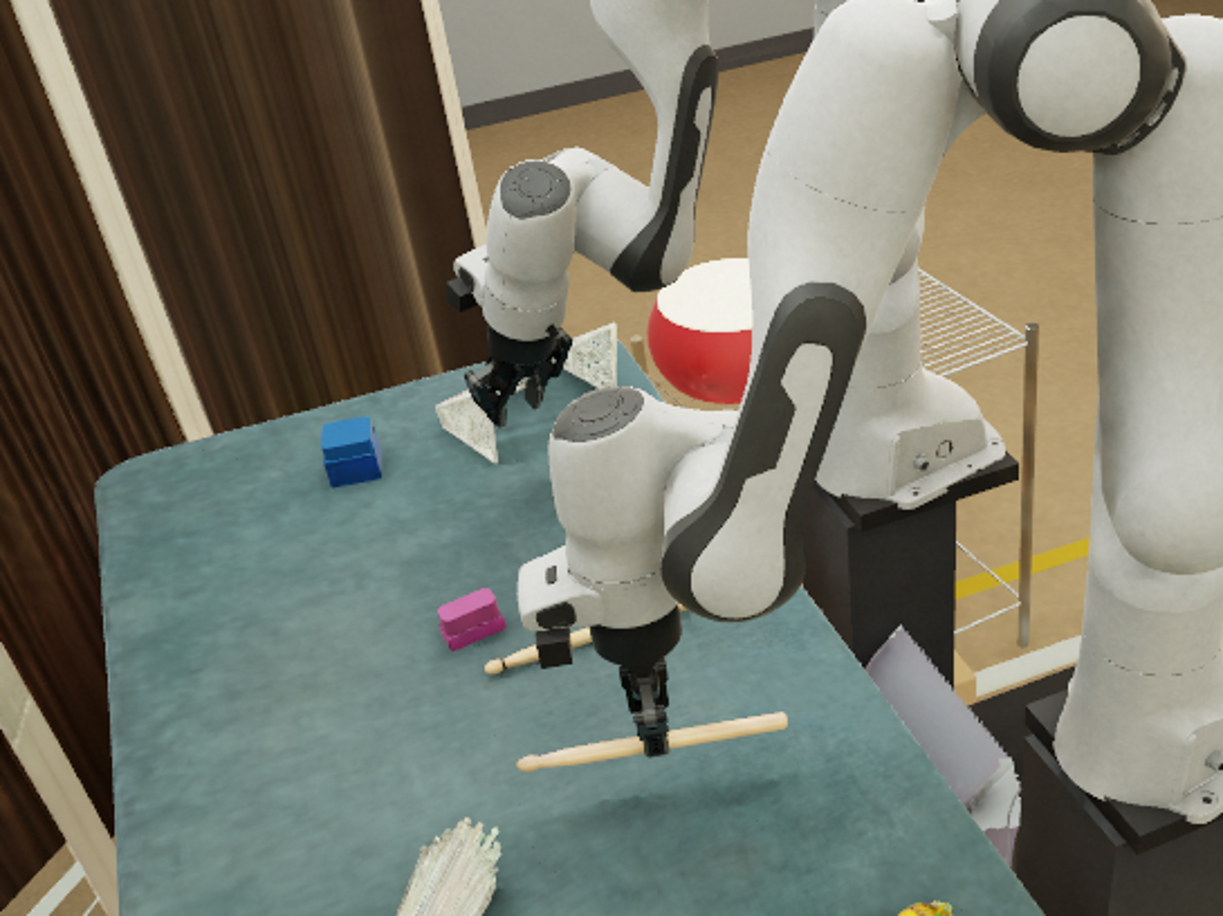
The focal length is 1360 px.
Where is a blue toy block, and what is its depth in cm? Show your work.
Location: (348, 459)
Opposite edges: (346, 419), (356, 482)
Apparent size = √((356 − 346)² + (482 − 419)²) = 64 px
Physical size ≈ 8.1 cm
Distance from the camera = focal length × physical size ÷ apparent size = 1360 × 8.1 ÷ 64 = 172.1 cm
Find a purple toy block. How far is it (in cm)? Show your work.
Location: (465, 623)
Opposite edges: (439, 632), (497, 606)
Apparent size = √((497 − 439)² + (632 − 606)²) = 64 px
Physical size ≈ 6.6 cm
Distance from the camera = focal length × physical size ÷ apparent size = 1360 × 6.6 ÷ 64 = 140.2 cm
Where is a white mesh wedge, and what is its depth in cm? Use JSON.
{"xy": [454, 409], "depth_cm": 171.8}
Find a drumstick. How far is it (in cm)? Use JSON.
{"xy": [699, 730], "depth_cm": 119.2}
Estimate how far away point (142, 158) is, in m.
1.828
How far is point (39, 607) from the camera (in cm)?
175.5
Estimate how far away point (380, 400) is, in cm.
183.8
